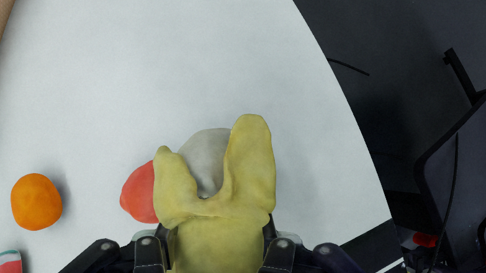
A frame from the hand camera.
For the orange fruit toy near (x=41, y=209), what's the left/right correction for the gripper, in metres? 0.166 metres to the left, more or less.
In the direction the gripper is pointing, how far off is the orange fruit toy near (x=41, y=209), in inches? 1.4 inches more.
